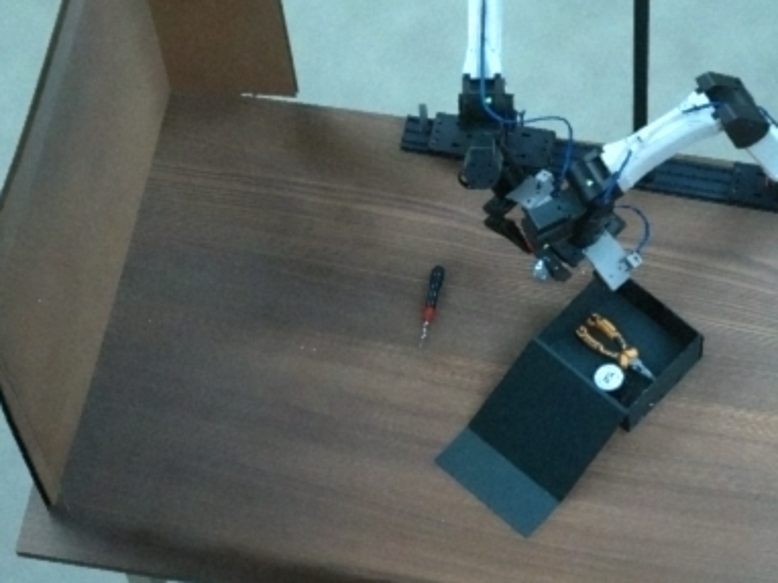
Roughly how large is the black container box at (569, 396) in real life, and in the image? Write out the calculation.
Physical size ~ 43.1 cm
Endpoints: (474, 496), (661, 301)
Apparent size = sqrt((661 - 474)**2 + (496 - 301)**2) = 270 px
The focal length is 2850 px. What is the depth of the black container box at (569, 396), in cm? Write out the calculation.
Distance from the camera = focal length * physical size / apparent size = 2850 * 43.1 / 270 = 454.9 cm
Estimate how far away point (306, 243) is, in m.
4.663
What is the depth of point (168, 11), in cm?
457.8
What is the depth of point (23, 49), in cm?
573.0
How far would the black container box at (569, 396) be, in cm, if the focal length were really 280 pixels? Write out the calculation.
Distance from the camera = focal length * physical size / apparent size = 280 * 43.1 / 270 = 44.7 cm
